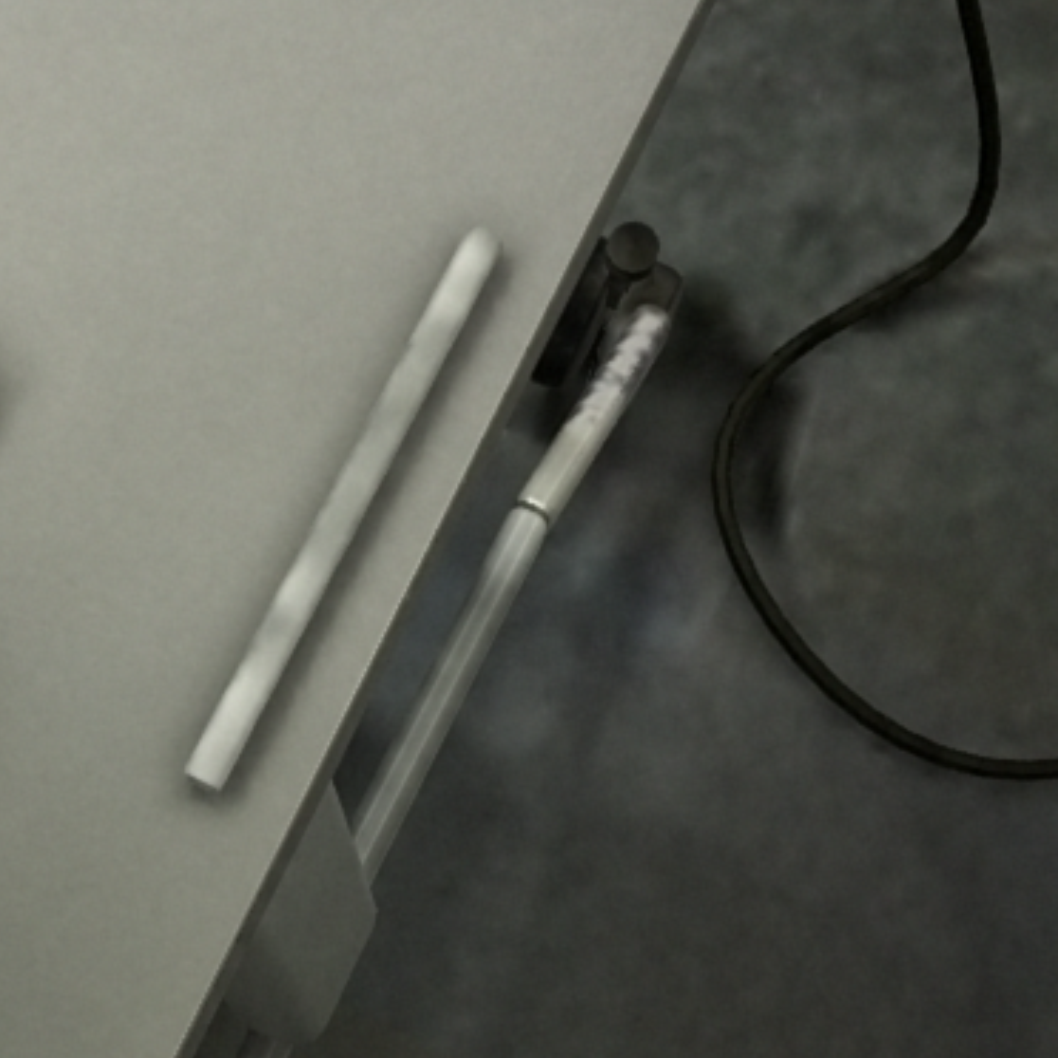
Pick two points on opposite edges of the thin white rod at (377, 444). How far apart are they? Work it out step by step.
Actual size ~ 12.6 cm
Edge pixels: (199, 786), (490, 230)
Apparent size = sqrt((490 - 199)**2 + (786 - 230)**2) = 628 px
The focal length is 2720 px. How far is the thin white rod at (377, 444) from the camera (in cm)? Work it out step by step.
Depth = focal length * actual size / apparent size = 2720 * 12.6 / 628 = 54.6 cm
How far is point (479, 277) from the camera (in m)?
0.536
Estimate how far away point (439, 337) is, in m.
0.533
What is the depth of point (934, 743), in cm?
125.8
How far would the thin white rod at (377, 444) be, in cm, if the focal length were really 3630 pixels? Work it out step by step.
Depth = focal length * actual size / apparent size = 3630 * 12.6 / 628 = 72.8 cm
